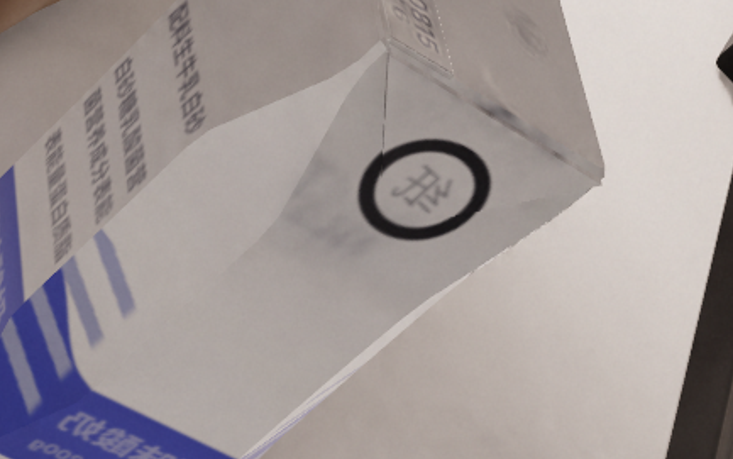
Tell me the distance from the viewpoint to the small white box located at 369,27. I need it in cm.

40.6

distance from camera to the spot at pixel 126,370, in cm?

43.4

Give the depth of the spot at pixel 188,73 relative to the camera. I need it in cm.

42.9

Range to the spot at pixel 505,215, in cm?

42.5

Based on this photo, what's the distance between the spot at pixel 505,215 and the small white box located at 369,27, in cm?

3.5

